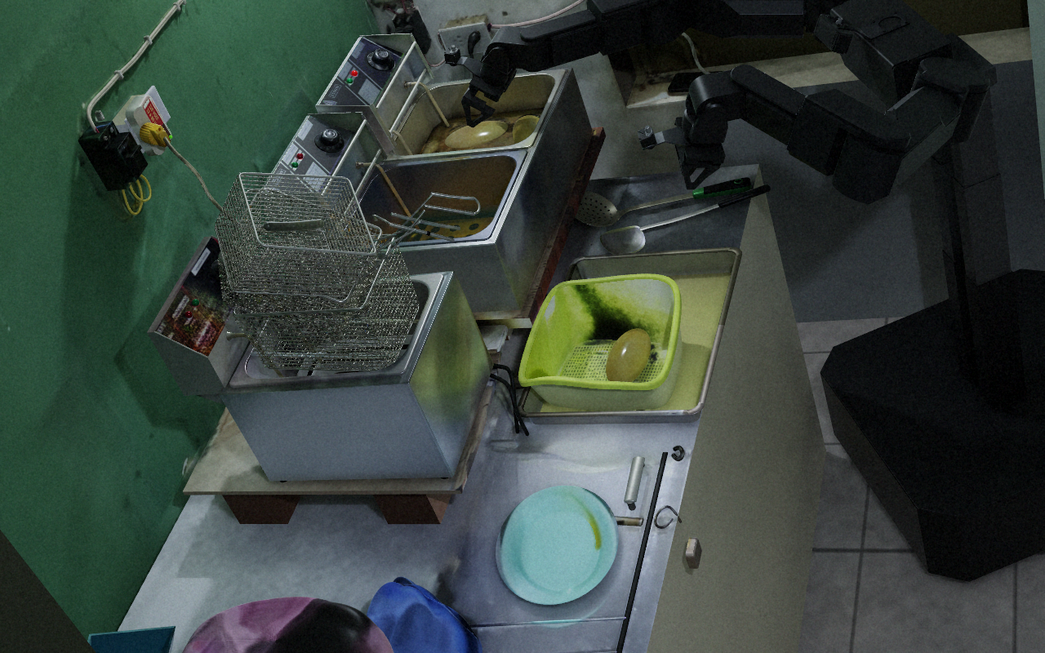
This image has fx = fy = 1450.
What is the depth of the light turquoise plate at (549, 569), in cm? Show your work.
Actual size ≈ 21.8 cm
Edges: (511, 590), (602, 499)
Apparent size = √((602 - 511)² + (590 - 499)²) = 129 px
Depth = focal length · actual size / apparent size = 1450 · 21.8 / 129 = 245.0 cm
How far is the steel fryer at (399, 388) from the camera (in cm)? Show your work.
Actual size ≈ 43.8 cm
Edges: (251, 450), (488, 352)
Apparent size = √((488 - 251)² + (450 - 352)²) = 256 px
Depth = focal length · actual size / apparent size = 1450 · 43.8 / 256 = 248.1 cm
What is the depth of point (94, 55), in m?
2.579
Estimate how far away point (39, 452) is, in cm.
240.7
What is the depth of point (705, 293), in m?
2.711
